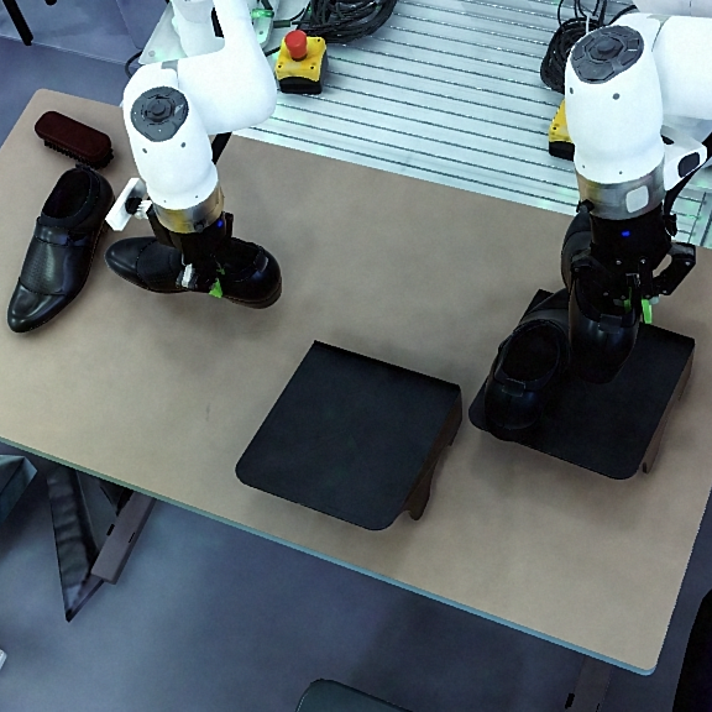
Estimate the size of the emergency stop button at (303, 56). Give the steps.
Actual span: about 9.7 cm
Edge pixels: (295, 93), (308, 37)
Apparent span = sqrt((308 - 295)^2 + (93 - 37)^2) = 57 px
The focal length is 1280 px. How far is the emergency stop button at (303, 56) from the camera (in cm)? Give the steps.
Distance = focal length * actual span / apparent span = 1280 * 9.7 / 57 = 217.8 cm
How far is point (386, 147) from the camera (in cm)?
211.5
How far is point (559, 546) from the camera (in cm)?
159.8
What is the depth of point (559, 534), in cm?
160.5
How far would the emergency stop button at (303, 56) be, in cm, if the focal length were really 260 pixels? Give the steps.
Distance = focal length * actual span / apparent span = 260 * 9.7 / 57 = 44.2 cm
